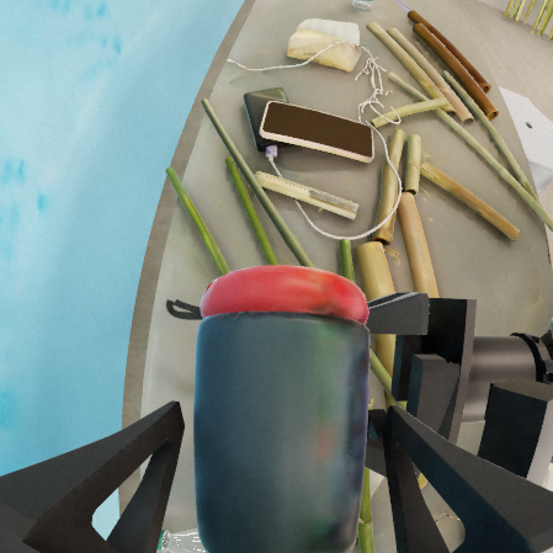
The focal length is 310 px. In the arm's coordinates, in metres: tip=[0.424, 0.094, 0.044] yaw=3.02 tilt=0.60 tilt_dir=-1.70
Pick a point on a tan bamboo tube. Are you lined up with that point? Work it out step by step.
Tan bamboo tube: pixel (415, 258)
Going straight down, the gripper lands at: (285, 392)
Offset right in the image ≈ 0.164 m
Offset up in the image ≈ 0.159 m
Image right, in the arm's axes = (cos(yaw), sin(yaw)) = (cos(3.02), sin(3.02)) = (-0.993, 0.121)
Image up, in the arm's axes = (-sin(yaw), cos(yaw)) = (-0.121, -0.993)
Move = offset right × image right + offset up × image up = 0.164 × (-0.993, 0.121) + 0.159 × (-0.121, -0.993) = (-0.182, -0.138) m
Target = tip + move = (0.424, 0.094) + (-0.182, -0.138) = (0.242, -0.044) m
Distance to move = √((-0.182)² + (-0.138)²) = 0.228 m
Lined up (within 0.02 m)? 0.228 ≥ 0.02, so no
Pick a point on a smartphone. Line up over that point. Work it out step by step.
Smartphone: pixel (334, 138)
Going straight down, the gripper lands at: (285, 392)
Offset right in the image ≈ 0.054 m
Offset up in the image ≈ 0.336 m
Image right, in the arm's axes = (cos(yaw), sin(yaw)) = (cos(3.02), sin(3.02)) = (-0.993, 0.121)
Image up, in the arm's axes = (-sin(yaw), cos(yaw)) = (-0.121, -0.993)
Move = offset right × image right + offset up × image up = 0.054 × (-0.993, 0.121) + 0.336 × (-0.121, -0.993) = (-0.094, -0.327) m
Target = tip + move = (0.424, 0.094) + (-0.094, -0.327) = (0.330, -0.233) m
Distance to move = √((-0.094)² + (-0.327)²) = 0.340 m
Lined up to begin with (within 0.02 m)? 0.340 ≥ 0.02, so no
